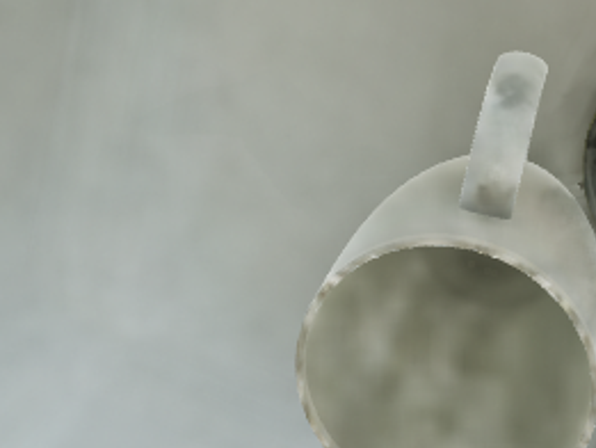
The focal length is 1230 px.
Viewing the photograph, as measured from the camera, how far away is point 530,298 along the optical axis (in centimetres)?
49.8

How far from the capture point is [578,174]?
49.5 centimetres

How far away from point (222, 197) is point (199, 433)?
0.104 meters

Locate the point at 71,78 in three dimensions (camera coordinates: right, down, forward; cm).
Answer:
(-9.0, -5.8, 49.3)

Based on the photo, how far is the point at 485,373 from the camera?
0.468m

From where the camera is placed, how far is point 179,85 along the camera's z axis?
1.705 ft

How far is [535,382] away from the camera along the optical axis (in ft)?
1.476

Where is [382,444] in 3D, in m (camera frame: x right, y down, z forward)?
(0.029, 0.075, 0.414)

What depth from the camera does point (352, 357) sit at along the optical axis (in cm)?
43.5

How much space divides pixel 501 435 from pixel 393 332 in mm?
63

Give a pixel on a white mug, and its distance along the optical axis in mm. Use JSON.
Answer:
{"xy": [425, 289], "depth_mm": 497}

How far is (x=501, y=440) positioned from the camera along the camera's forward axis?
1.391ft

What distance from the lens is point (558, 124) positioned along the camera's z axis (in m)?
0.488

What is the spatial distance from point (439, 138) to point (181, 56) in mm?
112
